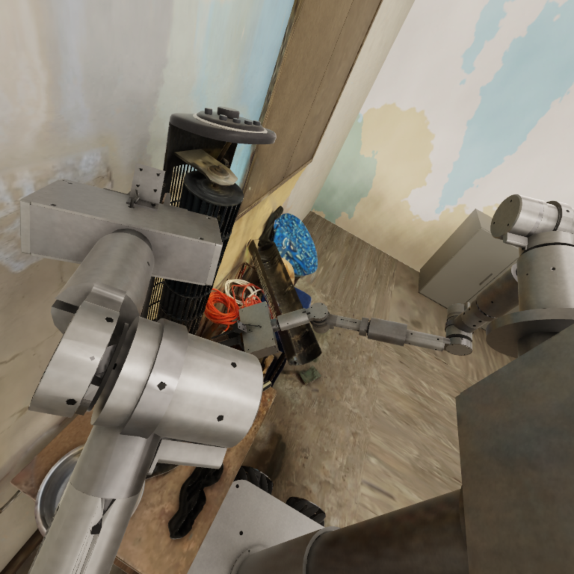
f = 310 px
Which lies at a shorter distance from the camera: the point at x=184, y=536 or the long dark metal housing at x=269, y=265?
the point at x=184, y=536
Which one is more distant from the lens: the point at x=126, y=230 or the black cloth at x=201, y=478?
the black cloth at x=201, y=478
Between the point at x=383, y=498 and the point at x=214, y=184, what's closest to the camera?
the point at x=214, y=184
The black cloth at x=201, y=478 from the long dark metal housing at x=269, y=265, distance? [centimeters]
about 105.4 cm
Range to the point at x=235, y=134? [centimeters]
about 37.3 cm
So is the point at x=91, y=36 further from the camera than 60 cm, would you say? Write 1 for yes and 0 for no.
0
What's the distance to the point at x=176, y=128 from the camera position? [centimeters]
about 43.8 cm
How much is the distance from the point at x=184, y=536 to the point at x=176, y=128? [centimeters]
about 78.9 cm
